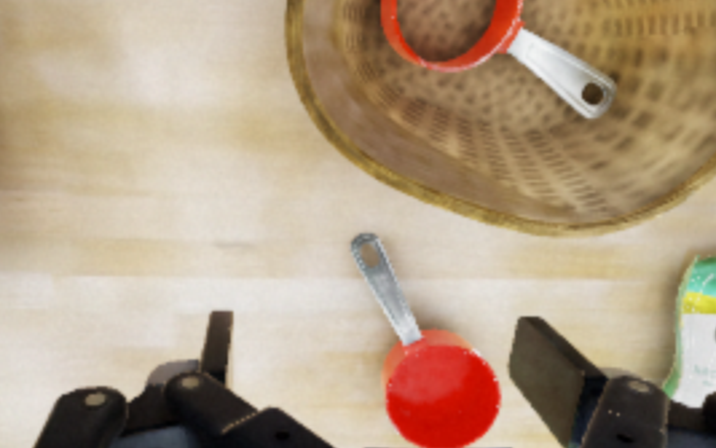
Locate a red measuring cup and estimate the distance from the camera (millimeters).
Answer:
[446,387], 362 millimeters

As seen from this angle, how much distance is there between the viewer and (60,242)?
0.29 metres

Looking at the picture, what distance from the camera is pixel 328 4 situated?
0.24 metres

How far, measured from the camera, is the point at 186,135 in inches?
11.26

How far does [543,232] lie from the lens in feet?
0.85

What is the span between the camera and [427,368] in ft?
1.18

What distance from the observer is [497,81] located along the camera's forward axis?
297mm

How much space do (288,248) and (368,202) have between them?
0.06m

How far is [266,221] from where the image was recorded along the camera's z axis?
0.31 m

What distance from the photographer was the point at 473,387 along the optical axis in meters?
0.36

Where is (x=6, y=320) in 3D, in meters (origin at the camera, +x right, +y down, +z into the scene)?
(-0.233, 0.064, 0.298)

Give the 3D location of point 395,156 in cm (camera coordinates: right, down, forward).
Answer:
(1.3, -3.1, 26.1)
